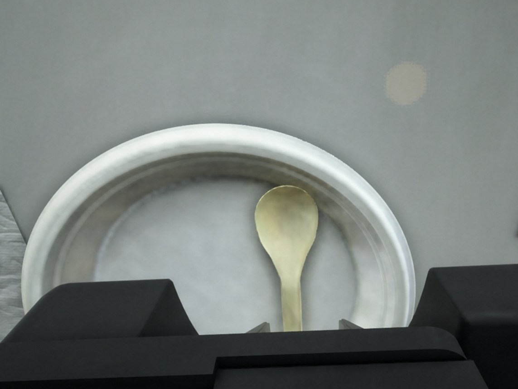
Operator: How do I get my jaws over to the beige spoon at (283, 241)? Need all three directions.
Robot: The fingertips need to go 1.0 cm left, 1.3 cm up and 4.9 cm forward.
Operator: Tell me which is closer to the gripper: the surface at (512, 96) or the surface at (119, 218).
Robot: The closer one is the surface at (119, 218).
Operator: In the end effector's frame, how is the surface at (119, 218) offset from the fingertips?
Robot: The hand-frame displacement from the fingertips to the surface at (119, 218) is 10.4 cm left, 2.7 cm up and 5.1 cm forward.
